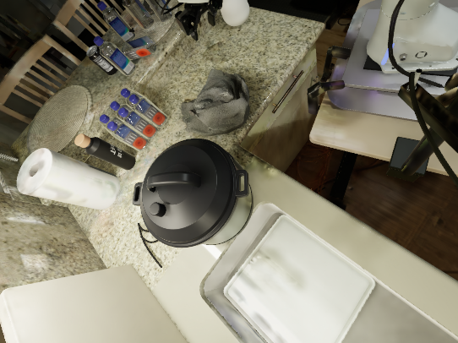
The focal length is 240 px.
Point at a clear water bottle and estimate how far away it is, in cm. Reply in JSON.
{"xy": [139, 17], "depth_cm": 103.4}
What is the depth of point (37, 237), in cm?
76.5
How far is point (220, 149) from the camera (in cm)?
61.8
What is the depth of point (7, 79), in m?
1.266
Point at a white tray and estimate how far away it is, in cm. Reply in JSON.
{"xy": [295, 306], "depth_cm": 75.3}
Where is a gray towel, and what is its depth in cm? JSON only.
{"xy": [225, 96], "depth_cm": 81.7}
